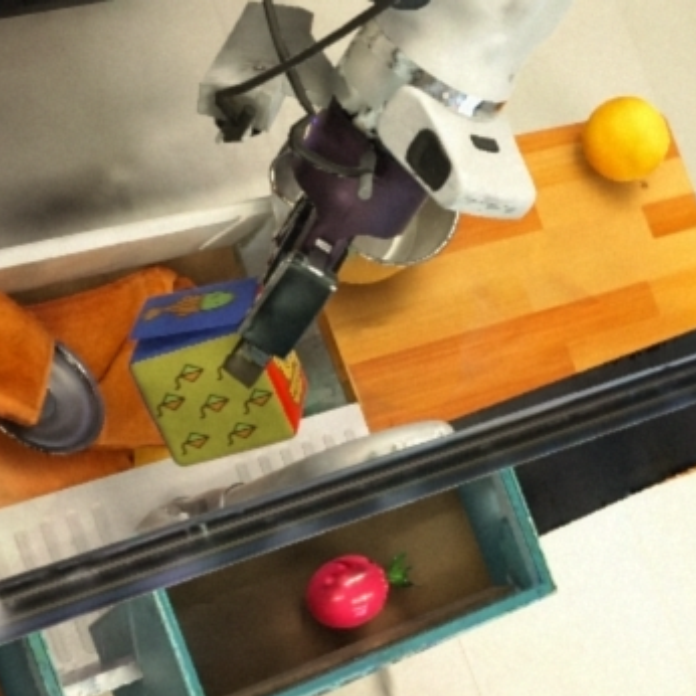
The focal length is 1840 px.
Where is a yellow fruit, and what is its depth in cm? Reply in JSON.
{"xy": [622, 125], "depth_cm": 143.0}
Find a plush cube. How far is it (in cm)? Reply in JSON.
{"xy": [204, 332], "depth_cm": 105.5}
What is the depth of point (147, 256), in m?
1.298
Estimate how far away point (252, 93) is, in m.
0.933
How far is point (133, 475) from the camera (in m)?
1.177
